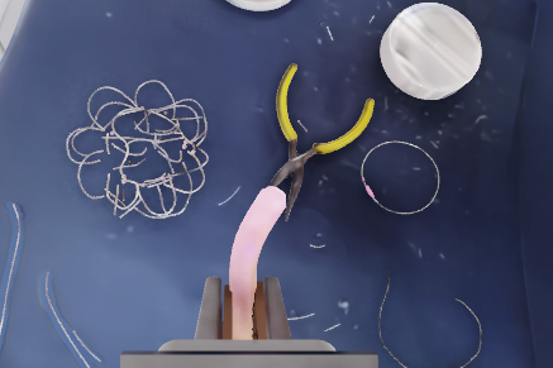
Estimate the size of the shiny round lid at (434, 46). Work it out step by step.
True span ≈ 8.1 cm
Opposite edges: (396, 85), (464, 17)
Span in pixels = √((464 - 396)² + (85 - 17)²) = 96 px
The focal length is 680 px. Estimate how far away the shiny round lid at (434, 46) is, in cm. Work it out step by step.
Depth = focal length · true span / span in pixels = 680 · 8.1 / 96 = 57.4 cm
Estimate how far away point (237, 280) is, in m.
0.168
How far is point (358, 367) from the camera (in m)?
0.071
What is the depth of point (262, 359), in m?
0.071
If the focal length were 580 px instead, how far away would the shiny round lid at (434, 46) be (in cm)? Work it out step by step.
Depth = focal length · true span / span in pixels = 580 · 8.1 / 96 = 48.9 cm
